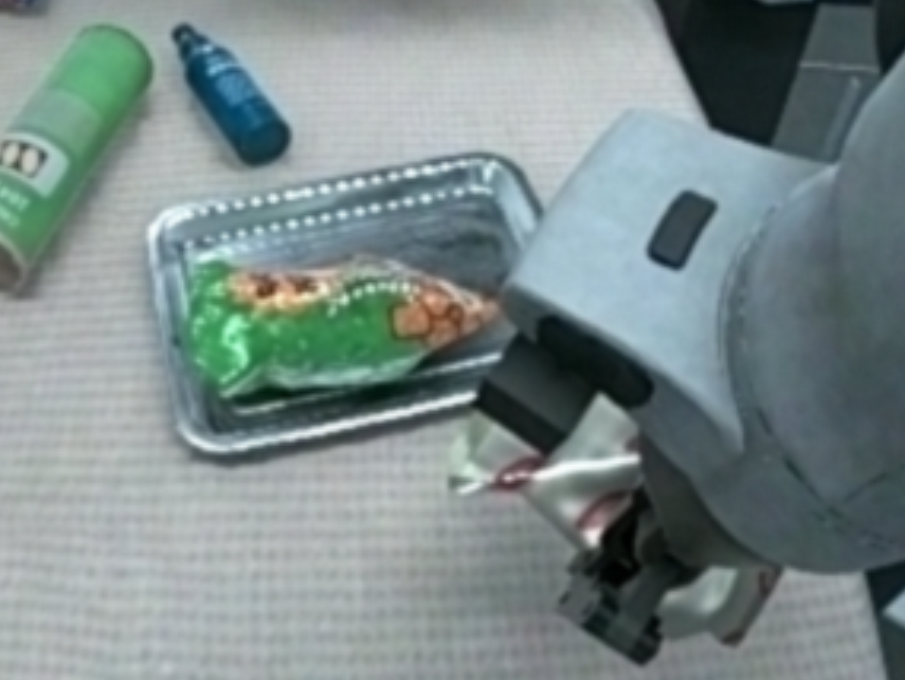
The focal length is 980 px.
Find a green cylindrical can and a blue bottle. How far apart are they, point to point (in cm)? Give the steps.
Green cylindrical can: at (96, 71), depth ~ 68.2 cm
Blue bottle: at (246, 131), depth ~ 66.8 cm
Difference across the image ~ 11.7 cm
Depth difference = 68.2 - 66.8 = 1.4 cm
Total distance = sqrt(difference across the image**2 + depth difference**2) = sqrt(11.7**2 + 1.4**2) = 11.8 cm
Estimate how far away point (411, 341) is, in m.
0.521
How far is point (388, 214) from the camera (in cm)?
65.9
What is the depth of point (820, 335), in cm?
15.6
